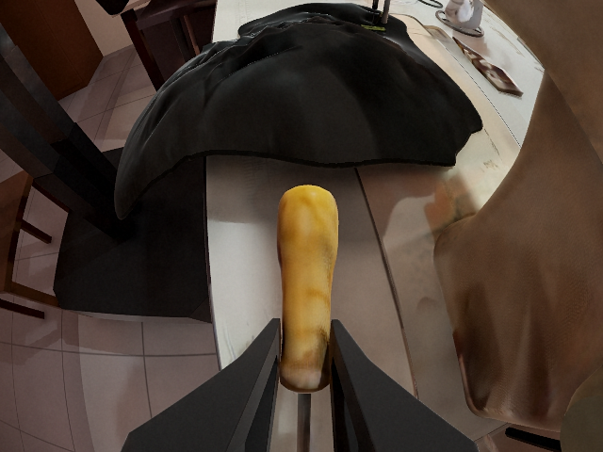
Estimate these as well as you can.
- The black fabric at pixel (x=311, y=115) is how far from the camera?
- 15.8 centimeters
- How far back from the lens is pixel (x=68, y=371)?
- 76.1 centimeters
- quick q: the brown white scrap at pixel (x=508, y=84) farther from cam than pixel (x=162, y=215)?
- Nope
